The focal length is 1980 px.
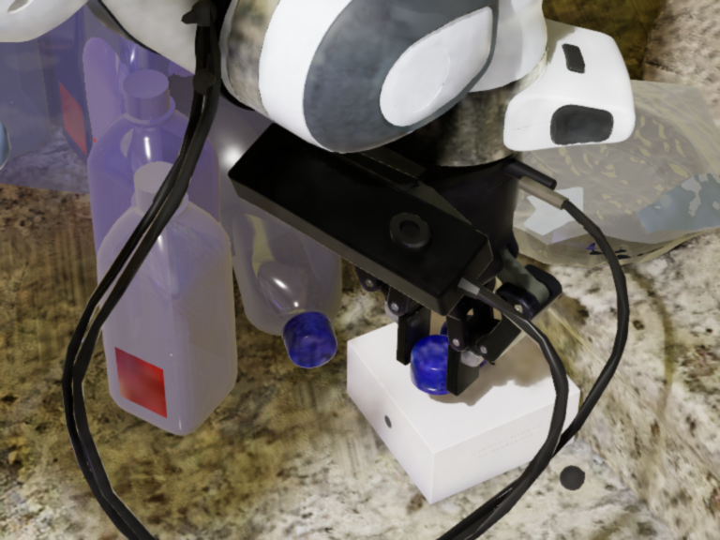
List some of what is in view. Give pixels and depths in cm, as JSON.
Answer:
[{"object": "clear bottle", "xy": [264, 255], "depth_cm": 119.7}]

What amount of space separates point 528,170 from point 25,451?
14.74 inches

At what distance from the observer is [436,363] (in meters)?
1.086

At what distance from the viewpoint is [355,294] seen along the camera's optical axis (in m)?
1.259

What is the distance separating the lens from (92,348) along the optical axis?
81.4cm

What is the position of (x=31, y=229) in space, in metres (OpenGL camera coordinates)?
(-0.216, 0.027, -1.299)

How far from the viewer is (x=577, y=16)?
1.281 m

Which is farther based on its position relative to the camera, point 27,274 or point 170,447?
point 27,274

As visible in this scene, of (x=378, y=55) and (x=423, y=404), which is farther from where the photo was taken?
(x=423, y=404)

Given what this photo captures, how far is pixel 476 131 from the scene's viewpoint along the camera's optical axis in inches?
36.77

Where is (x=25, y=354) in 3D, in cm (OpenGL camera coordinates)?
(-20.5, -5.2, -121.7)

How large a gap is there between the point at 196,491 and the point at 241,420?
6.0 centimetres

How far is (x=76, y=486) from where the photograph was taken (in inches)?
44.99

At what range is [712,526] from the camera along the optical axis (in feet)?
3.552

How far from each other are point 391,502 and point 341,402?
0.082 meters

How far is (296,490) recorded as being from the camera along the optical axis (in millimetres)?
1142

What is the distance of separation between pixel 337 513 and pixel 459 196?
0.807 feet

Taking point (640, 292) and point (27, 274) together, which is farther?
point (27, 274)
